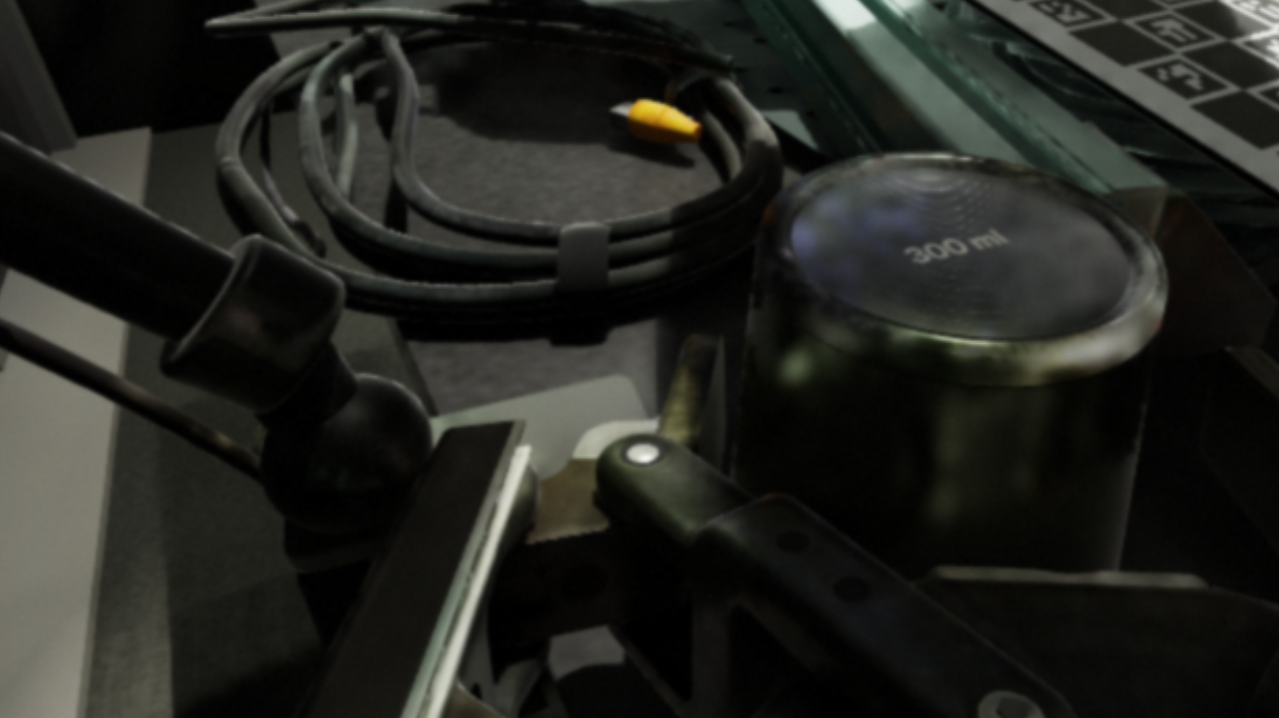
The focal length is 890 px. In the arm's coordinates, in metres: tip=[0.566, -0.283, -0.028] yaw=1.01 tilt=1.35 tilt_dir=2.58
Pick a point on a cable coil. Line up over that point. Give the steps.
Cable coil: at (457, 274)
Spot straight below the gripper: (934, 457)
Error right in the picture ≈ -0.116 m
Error up in the picture ≈ 0.047 m
Picture right, in the arm's axes = (cos(yaw), sin(yaw)) = (cos(1.01), sin(1.01)) = (0.532, 0.847)
Picture up, in the arm's axes = (-sin(yaw), cos(yaw)) = (-0.847, 0.532)
Move = error right × picture right + error up × picture up = -0.116 × (0.532, 0.847) + 0.047 × (-0.847, 0.532) = (-0.102, -0.073) m
Goal = tip + move = (0.566, -0.283) + (-0.102, -0.073) = (0.464, -0.356) m
Length of the move = √((-0.102)² + (-0.073)²) = 0.125 m
Lined up before the move (within 0.02 m)? 0.125 ≥ 0.02, so no
